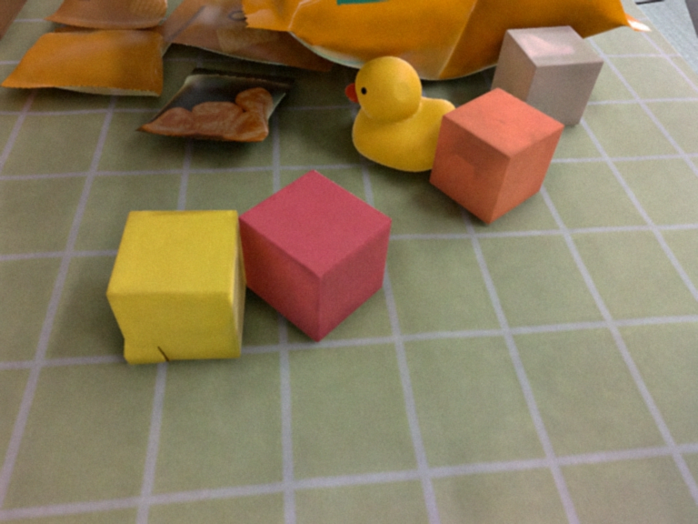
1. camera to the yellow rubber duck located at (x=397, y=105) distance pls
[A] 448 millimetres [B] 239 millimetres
B
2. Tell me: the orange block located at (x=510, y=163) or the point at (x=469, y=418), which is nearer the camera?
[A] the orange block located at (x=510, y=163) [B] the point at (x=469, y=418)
B
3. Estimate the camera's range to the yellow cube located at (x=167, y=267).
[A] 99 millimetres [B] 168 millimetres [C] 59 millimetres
B
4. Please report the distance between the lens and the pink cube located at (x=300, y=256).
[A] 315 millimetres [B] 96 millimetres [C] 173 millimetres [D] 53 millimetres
C
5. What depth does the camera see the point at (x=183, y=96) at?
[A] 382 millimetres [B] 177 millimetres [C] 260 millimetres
C
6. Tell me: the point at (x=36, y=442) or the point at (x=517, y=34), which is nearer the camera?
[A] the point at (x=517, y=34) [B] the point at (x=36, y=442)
B
